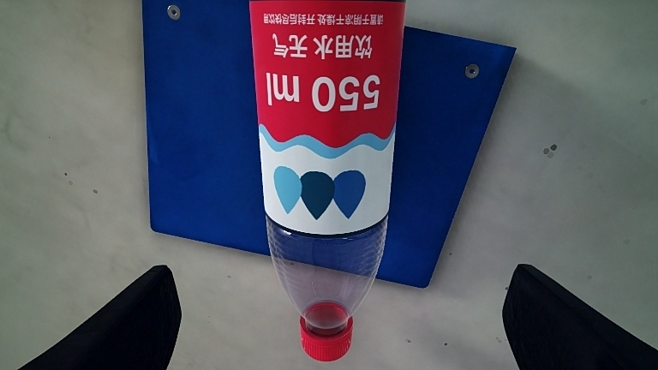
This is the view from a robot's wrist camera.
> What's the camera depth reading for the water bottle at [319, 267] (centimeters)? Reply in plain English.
In camera coordinates, the water bottle at [319, 267] has a depth of 17.1 cm.
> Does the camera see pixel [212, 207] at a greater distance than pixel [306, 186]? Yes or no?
Yes
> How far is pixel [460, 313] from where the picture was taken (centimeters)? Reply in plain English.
From the viewpoint of this photo, pixel [460, 313] is 26.6 cm away.
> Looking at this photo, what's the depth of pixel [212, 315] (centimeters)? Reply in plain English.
Looking through the camera, pixel [212, 315] is about 28.9 cm away.
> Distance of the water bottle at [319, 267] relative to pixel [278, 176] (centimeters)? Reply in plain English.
Going straight from pixel [278, 176] to the water bottle at [319, 267] covers 4.6 cm.
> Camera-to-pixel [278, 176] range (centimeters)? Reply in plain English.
The z-distance from the camera to pixel [278, 176] is 15.9 cm.
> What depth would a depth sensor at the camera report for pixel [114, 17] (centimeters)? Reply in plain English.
Pixel [114, 17] appears at a camera distance of 21.4 cm.
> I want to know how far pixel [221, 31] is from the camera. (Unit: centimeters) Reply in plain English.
From where the picture was taken, pixel [221, 31] is about 19.2 cm away.
